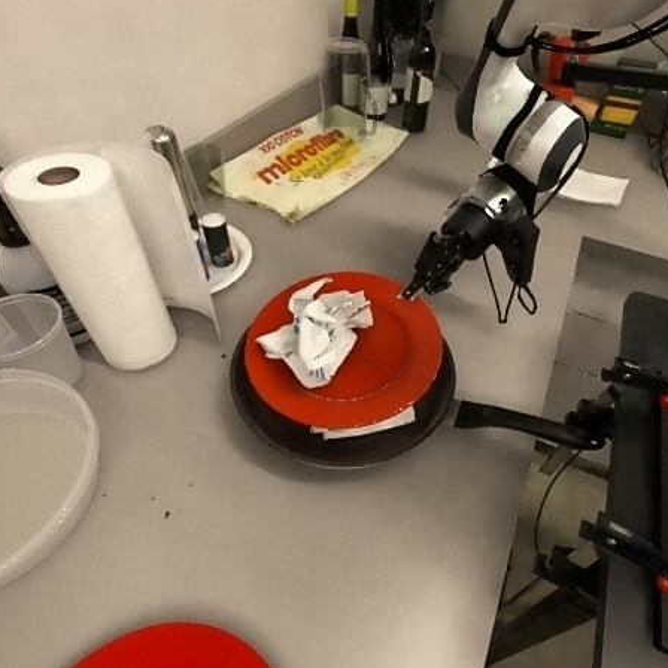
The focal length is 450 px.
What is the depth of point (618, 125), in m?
1.297
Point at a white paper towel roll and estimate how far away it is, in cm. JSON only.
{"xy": [148, 252], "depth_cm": 67.5}
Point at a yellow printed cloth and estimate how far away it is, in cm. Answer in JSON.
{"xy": [288, 185], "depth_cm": 102.1}
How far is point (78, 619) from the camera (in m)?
0.459
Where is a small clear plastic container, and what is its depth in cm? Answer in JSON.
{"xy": [24, 319], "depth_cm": 62.2}
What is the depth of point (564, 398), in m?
1.379
